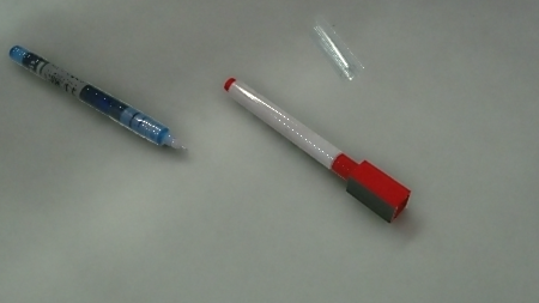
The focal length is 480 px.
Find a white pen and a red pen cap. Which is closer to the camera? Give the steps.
White pen: pixel (249, 100), depth: about 23.5 cm
Red pen cap: pixel (381, 200), depth: about 19.3 cm
Depths: 19.3 < 23.5
Answer: red pen cap
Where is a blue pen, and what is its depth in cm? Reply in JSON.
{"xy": [132, 121], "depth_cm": 22.9}
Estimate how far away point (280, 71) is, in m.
0.26
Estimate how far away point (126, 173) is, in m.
0.22
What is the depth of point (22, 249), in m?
0.20
